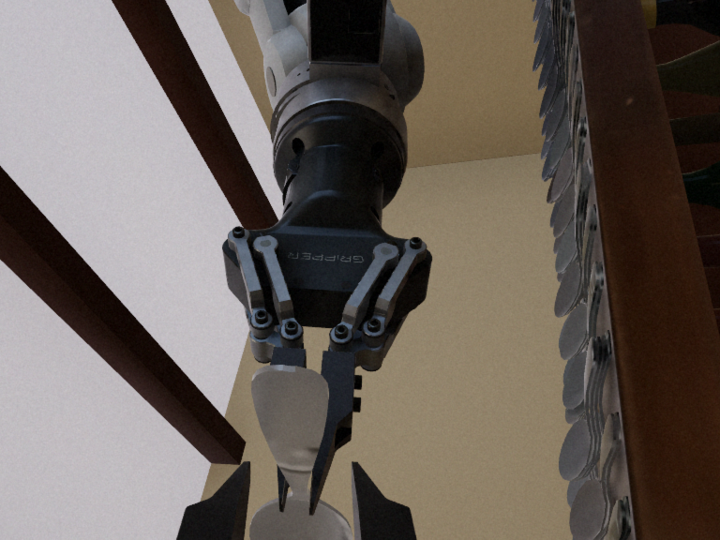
Operator: Based on this photo, what's the distance between the spoon located at column 574, row 452 and pixel column 46, row 227 in inches? Answer in JSON.
Robot: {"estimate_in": 68.1}
Operator: Please report the distance between the lens and the spoon located at column 574, row 452. [inches] Answer in JSON.
Robot: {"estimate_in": 20.9}
Operator: Which is nearest the camera out of pixel column 67, row 289 and pixel column 715, row 137? Answer in JSON.
Robot: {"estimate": "pixel column 715, row 137"}
Operator: How far is pixel column 46, row 227 from where the picture was taken in inches? Answer in JSON.
Robot: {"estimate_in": 72.7}
Operator: pixel column 201, row 522 or pixel column 304, row 97 nearer to camera
Answer in JSON.
Robot: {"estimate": "pixel column 201, row 522"}
Operator: Guess how far pixel column 332, row 50 is from the lens. [inches] Answer in JSON.
Robot: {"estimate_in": 13.2}
Operator: Where along the depth axis is pixel column 322, row 100, counting from the camera in inches? Answer in JSON.
Robot: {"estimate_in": 13.1}
Operator: What distance is there between pixel column 332, row 50 and pixel column 322, row 100 in inches? Answer in JSON.
Robot: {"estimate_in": 1.1}
